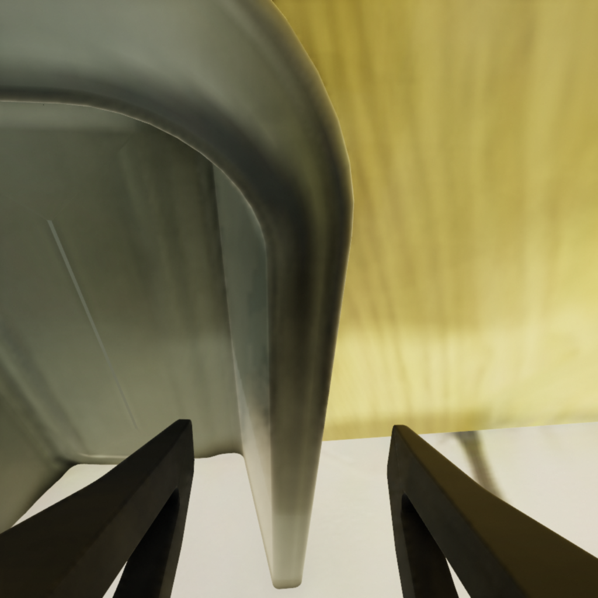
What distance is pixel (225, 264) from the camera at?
Around 12.2 cm.
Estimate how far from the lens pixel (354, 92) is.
Around 10.0 cm.
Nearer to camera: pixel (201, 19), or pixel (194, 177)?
Pixel (201, 19).
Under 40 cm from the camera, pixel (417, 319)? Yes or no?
Yes.
